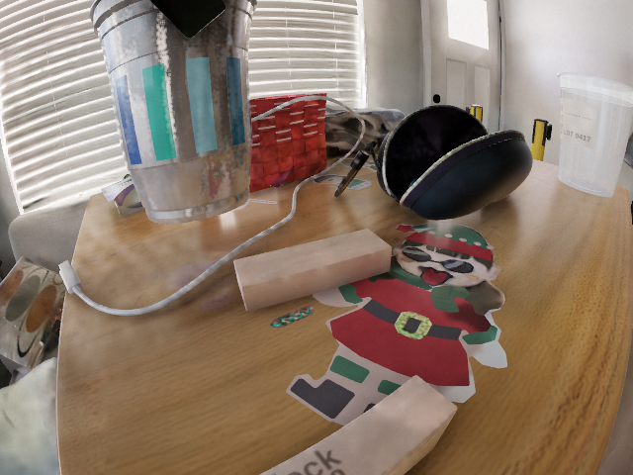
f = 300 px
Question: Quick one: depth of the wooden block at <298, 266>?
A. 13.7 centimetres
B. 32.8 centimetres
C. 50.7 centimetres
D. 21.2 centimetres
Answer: A.

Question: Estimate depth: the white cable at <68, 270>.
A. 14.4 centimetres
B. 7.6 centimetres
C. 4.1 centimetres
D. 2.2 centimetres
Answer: A.

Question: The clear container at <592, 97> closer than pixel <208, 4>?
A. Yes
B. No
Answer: B.

